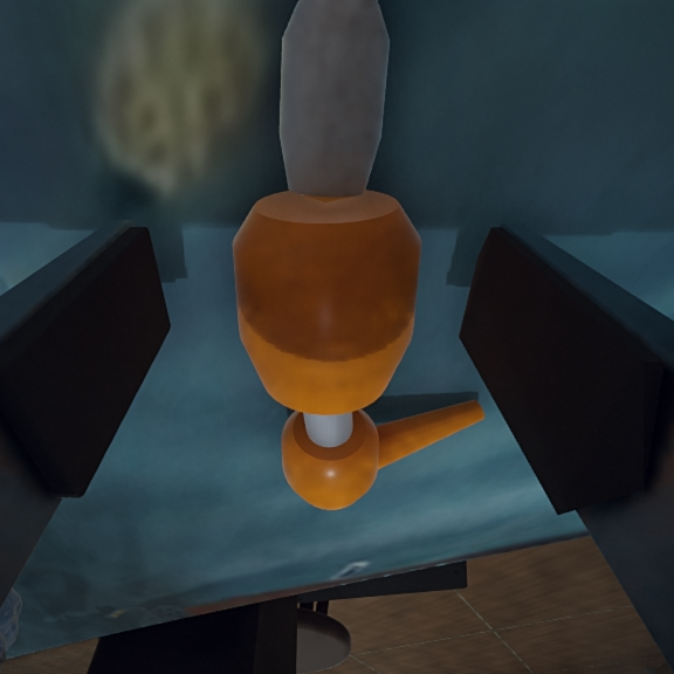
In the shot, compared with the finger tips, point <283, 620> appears lower.
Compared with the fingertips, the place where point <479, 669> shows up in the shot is lower.
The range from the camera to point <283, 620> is 35.8 cm.
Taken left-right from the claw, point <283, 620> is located 1.9 cm left.
